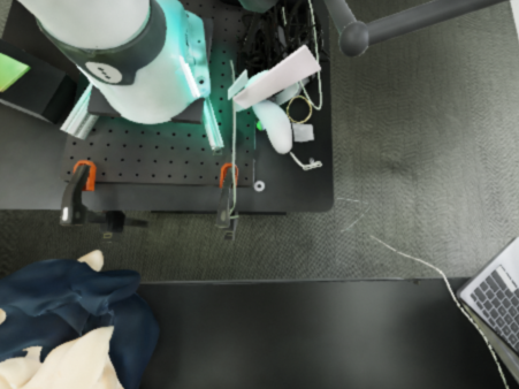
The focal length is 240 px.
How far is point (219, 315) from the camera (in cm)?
40.6
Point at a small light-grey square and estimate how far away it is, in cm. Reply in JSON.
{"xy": [304, 135], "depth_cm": 45.4}
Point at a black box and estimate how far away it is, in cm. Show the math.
Pixel: (40, 91)
Opposite edges: (14, 108), (40, 60)
Size in the image = sqrt((40 - 14)**2 + (108 - 60)**2) = 55 px
Physical size ~ 8.9 cm
Distance = focal length * physical size / size in the image = 240 * 8.9 / 55 = 38.8 cm
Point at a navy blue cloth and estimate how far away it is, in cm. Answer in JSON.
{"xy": [27, 296], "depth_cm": 31.5}
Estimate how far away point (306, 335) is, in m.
0.419
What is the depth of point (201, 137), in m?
0.421
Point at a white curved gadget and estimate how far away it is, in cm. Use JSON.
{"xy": [276, 119], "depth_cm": 39.7}
